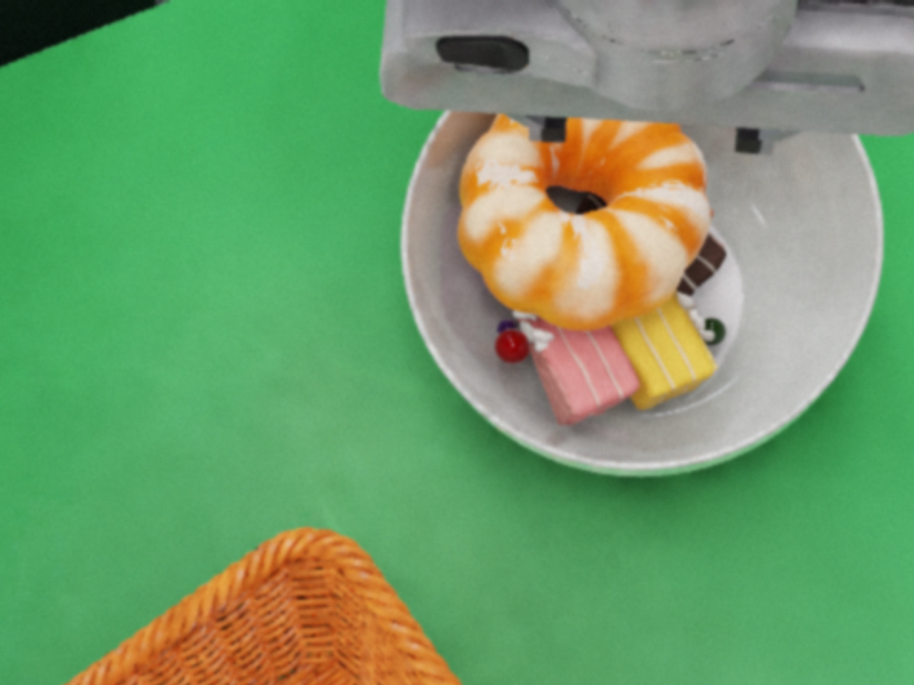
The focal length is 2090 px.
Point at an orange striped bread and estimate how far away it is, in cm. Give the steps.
Position in the image: (668, 209)
Edges: (459, 218), (708, 230)
Span in the image = √((708 − 459)² + (230 − 218)²) = 249 px
Physical span ≈ 10.7 cm
Depth = focal length × physical span / span in the image = 2090 × 10.7 / 249 = 89.8 cm
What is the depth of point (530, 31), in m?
0.67
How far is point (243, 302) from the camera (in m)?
0.98
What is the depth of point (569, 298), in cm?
87.7
